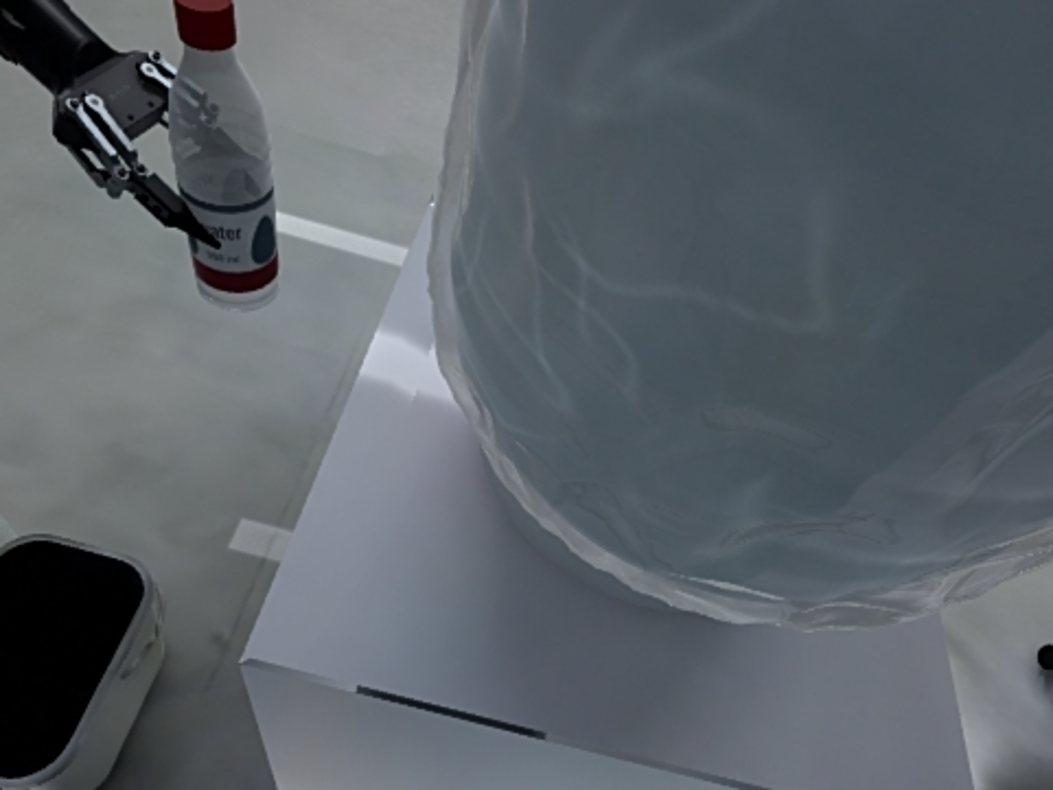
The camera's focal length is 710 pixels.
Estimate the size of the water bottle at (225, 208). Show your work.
True span ≈ 18.4 cm
Edges: (212, 52), (235, 310)
Span in pixels = sqrt((235 - 212)^2 + (310 - 52)^2) = 259 px
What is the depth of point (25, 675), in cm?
97.4
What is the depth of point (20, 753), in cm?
94.8
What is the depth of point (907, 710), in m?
0.305
